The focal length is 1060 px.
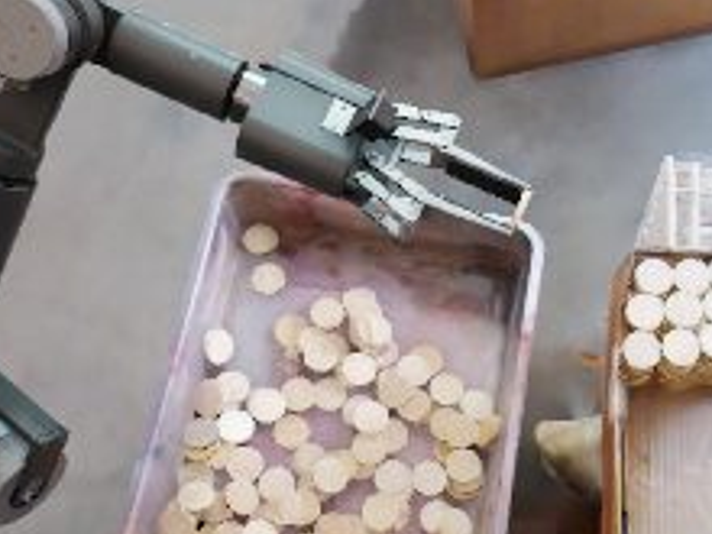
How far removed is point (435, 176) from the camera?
1.787m

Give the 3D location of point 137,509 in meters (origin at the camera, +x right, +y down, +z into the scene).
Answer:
(-0.193, 0.218, 0.962)

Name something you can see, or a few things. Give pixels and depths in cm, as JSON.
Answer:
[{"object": "shallow rectangular tray", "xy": [477, 322], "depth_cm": 111.8}]

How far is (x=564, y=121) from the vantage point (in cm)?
179.9

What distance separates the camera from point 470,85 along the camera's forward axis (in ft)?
6.046

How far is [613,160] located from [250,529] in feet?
3.346

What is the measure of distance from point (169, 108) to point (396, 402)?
38.68 inches

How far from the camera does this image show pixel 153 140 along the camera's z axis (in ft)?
6.122

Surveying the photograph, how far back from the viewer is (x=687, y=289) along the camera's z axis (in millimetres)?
968

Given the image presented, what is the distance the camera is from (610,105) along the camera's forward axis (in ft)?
5.911

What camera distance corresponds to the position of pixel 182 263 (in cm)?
177.7

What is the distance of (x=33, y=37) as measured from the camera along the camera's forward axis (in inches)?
28.43

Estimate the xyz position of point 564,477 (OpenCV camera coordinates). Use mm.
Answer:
(263, 266, 1308)
